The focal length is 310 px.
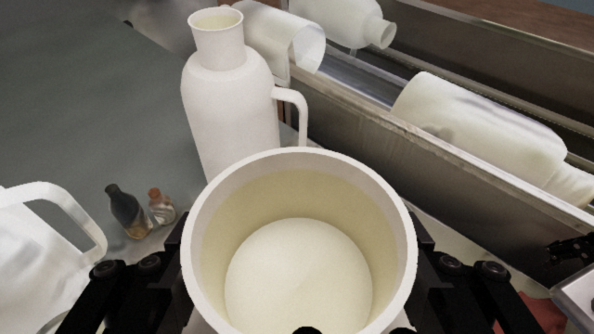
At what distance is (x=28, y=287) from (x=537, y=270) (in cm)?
64.5

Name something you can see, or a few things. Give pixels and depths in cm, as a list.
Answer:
- dark bottle [122, 213]: 42.3 cm
- small bottle [162, 206]: 45.8 cm

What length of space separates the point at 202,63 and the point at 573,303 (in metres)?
0.402

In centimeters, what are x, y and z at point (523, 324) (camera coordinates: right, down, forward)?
(4.5, 3.1, 6.1)

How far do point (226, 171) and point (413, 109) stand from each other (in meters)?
0.437

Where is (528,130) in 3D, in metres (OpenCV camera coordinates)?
(0.310, -0.049, 0.417)

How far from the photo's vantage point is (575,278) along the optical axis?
21.8 centimetres

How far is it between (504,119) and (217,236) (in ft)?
1.517

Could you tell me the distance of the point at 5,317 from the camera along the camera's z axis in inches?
12.40

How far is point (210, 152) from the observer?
1.416 ft

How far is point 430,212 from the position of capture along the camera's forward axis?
544 millimetres

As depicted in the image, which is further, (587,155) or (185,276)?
(587,155)

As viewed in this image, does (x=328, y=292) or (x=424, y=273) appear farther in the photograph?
(x=328, y=292)

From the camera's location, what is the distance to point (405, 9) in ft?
2.756

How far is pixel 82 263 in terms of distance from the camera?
15.58 inches

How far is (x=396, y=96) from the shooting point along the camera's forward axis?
85.1 centimetres

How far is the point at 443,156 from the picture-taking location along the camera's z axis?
0.457m

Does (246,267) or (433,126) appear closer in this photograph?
(246,267)
